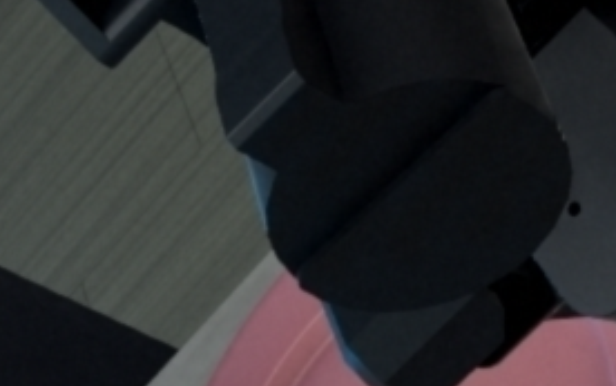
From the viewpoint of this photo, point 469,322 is fifty-three centimetres away.
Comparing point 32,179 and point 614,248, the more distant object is point 32,179.
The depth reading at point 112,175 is two hundred twenty-nine centimetres.
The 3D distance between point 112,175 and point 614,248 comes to one hundred eighty-five centimetres.
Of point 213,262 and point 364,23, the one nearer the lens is point 364,23.
